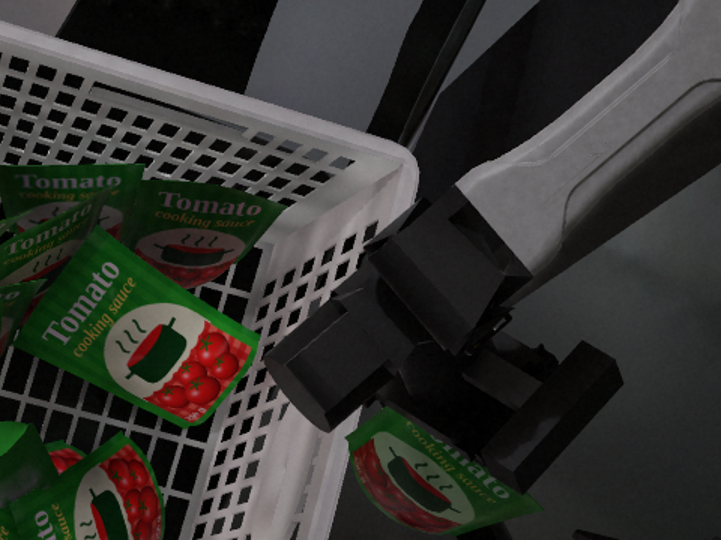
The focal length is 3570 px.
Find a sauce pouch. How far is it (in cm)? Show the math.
Location: (137, 356)
Opposite edges: (53, 283), (223, 398)
Span in the image = sqrt((223 - 53)^2 + (398 - 283)^2) = 205 px
Physical span ≈ 16.4 cm
Distance = focal length * physical span / span in the image = 3570 * 16.4 / 205 = 285.6 cm
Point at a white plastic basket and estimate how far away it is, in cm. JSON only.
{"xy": [370, 186], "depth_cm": 260.9}
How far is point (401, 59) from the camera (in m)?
2.730
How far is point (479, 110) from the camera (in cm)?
284.9
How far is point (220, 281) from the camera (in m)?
2.797
